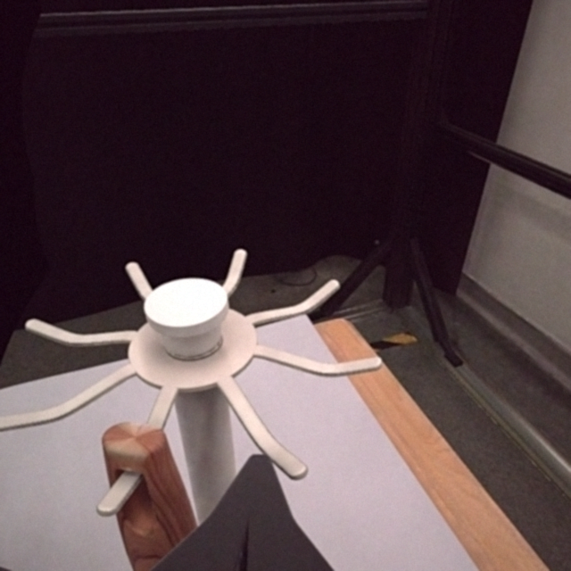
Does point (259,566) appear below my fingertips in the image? yes
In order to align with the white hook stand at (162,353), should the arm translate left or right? left
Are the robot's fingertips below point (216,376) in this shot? yes
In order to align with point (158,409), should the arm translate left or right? left
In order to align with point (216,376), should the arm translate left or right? left
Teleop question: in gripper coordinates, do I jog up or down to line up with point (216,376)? up
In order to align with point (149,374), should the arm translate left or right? left
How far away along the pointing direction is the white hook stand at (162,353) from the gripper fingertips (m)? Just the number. 0.038
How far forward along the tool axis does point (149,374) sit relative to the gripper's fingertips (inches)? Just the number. 1.1
